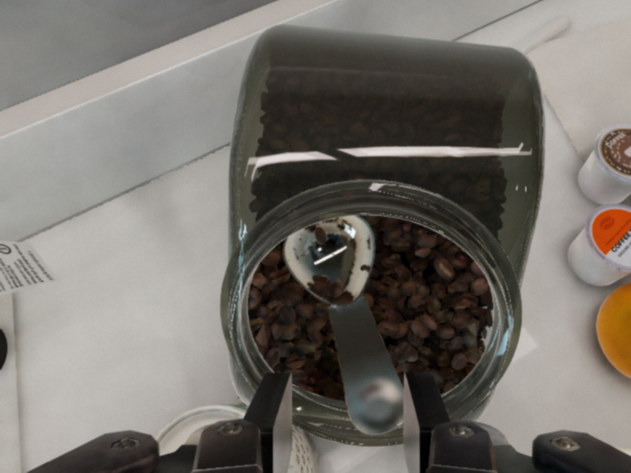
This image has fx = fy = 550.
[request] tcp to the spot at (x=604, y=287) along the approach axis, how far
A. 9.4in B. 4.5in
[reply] A.
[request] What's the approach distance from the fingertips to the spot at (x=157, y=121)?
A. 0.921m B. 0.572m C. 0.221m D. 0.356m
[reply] C.
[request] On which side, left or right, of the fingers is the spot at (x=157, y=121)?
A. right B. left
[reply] B.
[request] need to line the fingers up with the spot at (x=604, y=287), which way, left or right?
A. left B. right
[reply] B.
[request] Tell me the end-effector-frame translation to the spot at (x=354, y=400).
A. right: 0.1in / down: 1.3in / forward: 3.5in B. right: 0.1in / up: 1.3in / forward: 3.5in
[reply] A.
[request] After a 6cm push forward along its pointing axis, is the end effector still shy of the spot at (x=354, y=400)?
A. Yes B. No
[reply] A.
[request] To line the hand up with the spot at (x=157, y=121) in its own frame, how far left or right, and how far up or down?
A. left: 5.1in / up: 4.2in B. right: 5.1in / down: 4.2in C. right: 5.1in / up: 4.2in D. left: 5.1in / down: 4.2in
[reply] A.
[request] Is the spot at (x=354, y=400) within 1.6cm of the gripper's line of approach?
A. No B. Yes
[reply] A.
